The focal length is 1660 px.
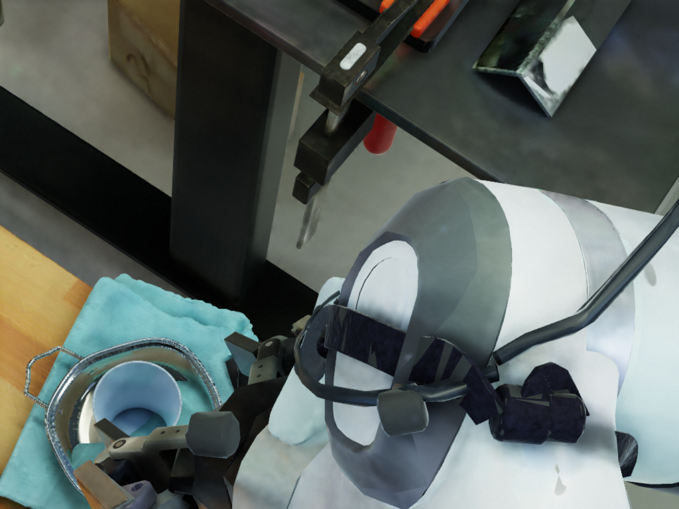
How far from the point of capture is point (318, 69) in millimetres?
933

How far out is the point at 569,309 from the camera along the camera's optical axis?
0.526 meters

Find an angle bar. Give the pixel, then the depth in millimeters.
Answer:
[554, 41], 927 millimeters

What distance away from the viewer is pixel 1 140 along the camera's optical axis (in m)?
1.615

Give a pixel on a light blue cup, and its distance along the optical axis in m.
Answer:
[147,393], 0.942 m

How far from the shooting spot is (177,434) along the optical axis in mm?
734

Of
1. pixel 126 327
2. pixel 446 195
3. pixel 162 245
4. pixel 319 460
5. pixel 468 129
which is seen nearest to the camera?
pixel 446 195

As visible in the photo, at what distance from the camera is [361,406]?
52.5 centimetres

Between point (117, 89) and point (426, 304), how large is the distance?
1.213 meters

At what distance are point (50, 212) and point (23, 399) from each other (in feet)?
2.235

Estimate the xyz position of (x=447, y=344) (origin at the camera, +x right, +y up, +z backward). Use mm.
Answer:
(33, -28, -513)

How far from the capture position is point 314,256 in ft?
5.407

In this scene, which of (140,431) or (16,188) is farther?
(16,188)

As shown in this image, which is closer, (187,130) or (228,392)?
(228,392)

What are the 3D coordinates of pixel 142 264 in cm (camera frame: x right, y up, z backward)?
(-18.9, -1.0, -159.0)

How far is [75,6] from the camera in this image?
5.662 ft

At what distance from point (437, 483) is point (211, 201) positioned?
896 mm

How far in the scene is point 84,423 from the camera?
0.960 meters

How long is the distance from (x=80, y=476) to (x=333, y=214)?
0.942 meters
